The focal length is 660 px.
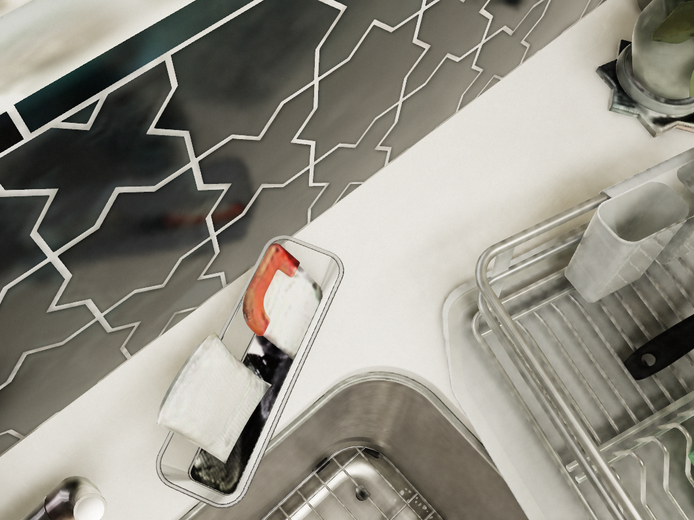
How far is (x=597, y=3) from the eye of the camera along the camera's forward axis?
2.637 feet

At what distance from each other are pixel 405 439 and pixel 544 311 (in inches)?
8.24

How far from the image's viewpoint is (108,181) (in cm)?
38.1

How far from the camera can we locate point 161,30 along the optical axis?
32.6 cm

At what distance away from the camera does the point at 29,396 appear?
1.650 ft

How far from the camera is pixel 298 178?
0.564 m

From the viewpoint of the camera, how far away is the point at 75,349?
1.642ft

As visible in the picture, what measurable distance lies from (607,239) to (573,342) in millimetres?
132

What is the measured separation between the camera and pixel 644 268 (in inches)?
23.01

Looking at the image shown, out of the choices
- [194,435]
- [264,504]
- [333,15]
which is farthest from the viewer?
[264,504]

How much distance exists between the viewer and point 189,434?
489mm

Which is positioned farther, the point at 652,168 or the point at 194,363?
the point at 652,168

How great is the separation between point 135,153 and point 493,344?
0.375 meters

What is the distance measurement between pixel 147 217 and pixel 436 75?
0.312 metres

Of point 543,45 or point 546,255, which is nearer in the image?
point 546,255

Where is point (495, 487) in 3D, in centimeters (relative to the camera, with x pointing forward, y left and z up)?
(61.3, -13.6, -20.9)

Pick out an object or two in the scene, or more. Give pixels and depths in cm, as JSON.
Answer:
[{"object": "metal dish rack", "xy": [594, 454], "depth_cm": 45.1}, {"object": "star-shaped trivet", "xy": [653, 120], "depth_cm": 73.6}, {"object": "serving spoon", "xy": [678, 345], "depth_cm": 57.7}, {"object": "wire grid", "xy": [375, 454], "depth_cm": 78.2}]

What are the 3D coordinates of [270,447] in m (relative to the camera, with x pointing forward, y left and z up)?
(0.583, 0.068, -0.166)
